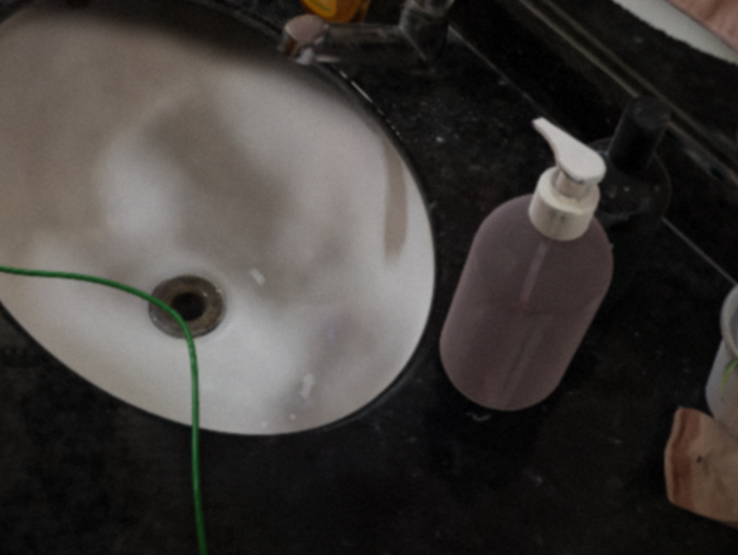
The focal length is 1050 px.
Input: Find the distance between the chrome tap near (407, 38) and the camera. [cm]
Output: Approx. 72.1 centimeters.
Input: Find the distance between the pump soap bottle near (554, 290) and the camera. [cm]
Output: Approx. 50.2 centimeters.
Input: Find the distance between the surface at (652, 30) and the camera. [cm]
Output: Approx. 64.7 centimeters.
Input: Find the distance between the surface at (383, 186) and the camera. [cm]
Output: Approx. 74.9 centimeters.
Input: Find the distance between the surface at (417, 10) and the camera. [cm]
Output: Approx. 70.9 centimeters.
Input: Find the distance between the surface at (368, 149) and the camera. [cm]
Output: Approx. 75.4 centimeters.
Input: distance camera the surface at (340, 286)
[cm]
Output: Approx. 78.3 centimeters.
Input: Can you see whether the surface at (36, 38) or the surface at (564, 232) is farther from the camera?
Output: The surface at (36, 38).
